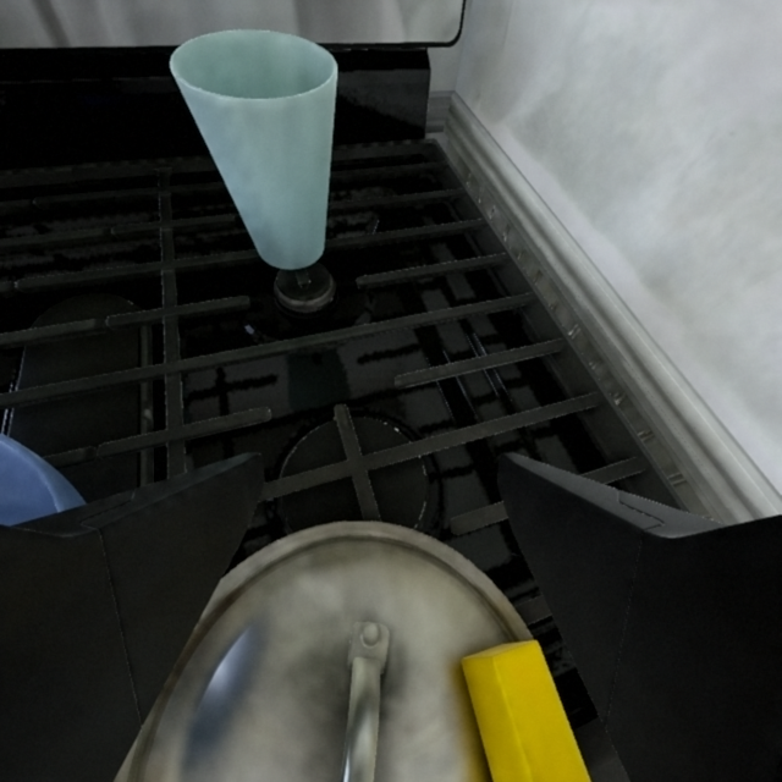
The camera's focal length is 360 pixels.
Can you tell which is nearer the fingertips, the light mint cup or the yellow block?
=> yellow block
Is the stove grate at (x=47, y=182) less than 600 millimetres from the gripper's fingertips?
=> yes
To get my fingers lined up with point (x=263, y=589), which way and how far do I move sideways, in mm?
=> 63 to the left
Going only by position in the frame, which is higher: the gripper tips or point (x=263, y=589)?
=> the gripper tips
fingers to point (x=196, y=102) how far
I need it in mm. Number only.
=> 217
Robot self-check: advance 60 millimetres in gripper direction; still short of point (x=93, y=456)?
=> yes
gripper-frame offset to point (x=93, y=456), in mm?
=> 173 to the left / 39 down / 100 forward
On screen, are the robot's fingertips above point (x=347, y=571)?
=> yes
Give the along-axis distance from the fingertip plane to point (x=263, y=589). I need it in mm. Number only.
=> 59
